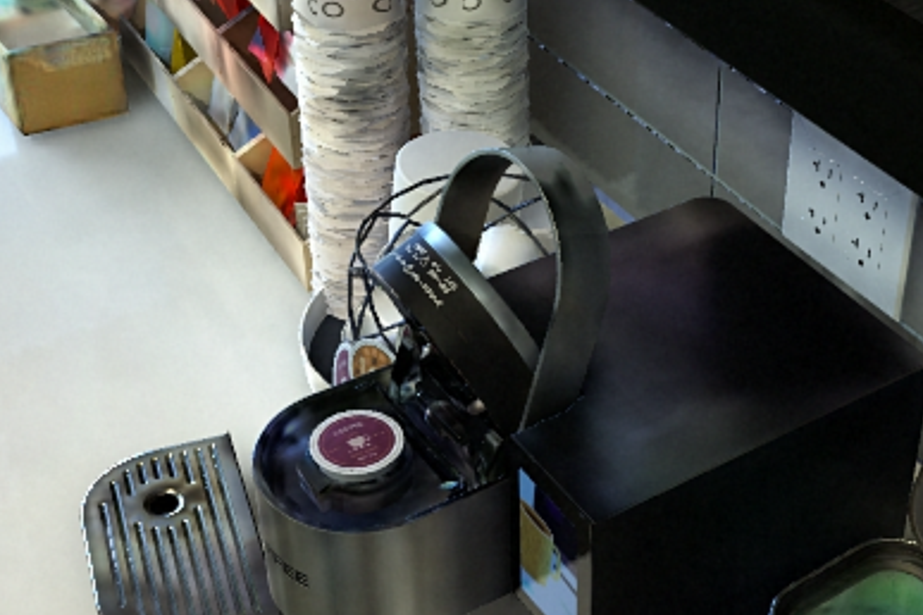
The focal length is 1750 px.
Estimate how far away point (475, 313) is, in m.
0.89
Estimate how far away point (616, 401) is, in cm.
94.3
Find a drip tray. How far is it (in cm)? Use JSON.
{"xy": [168, 542], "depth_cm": 125.0}
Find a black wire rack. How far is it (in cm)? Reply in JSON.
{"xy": [380, 311], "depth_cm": 122.0}
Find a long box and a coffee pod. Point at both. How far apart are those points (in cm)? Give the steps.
Long box: at (53, 77), depth ~ 172.3 cm
Coffee pod: at (363, 435), depth ~ 95.4 cm
Offset in the image plane ~ 50.2 cm
Depth offset = 172.3 - 95.4 = 76.9 cm
Straight-line distance = sqrt(offset in the image plane**2 + depth offset**2) = sqrt(50.2**2 + 76.9**2) = 91.8 cm
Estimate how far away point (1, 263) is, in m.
1.58
